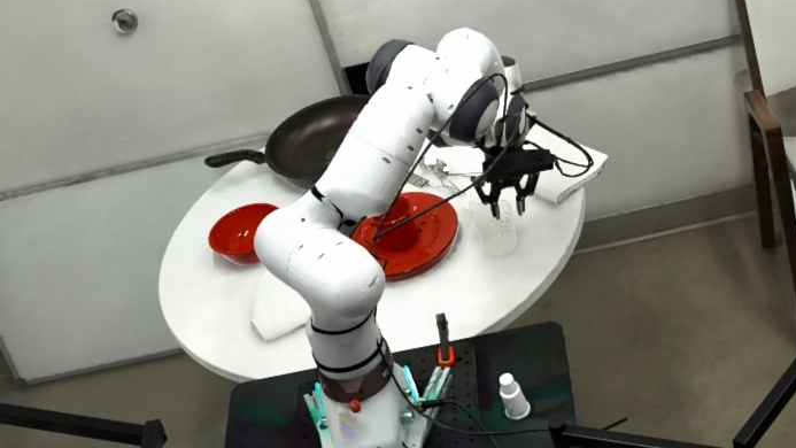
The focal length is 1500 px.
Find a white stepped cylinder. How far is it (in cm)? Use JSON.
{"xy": [515, 399], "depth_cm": 240.5}
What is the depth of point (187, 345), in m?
2.971
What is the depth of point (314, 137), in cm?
347.3
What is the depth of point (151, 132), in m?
3.813
